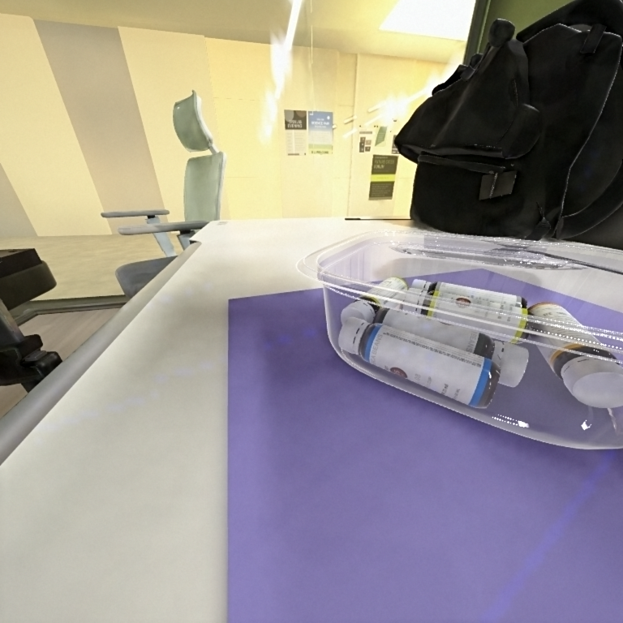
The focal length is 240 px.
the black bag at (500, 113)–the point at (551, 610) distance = 64 cm
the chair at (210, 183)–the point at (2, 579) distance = 143 cm
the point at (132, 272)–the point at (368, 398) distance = 141 cm
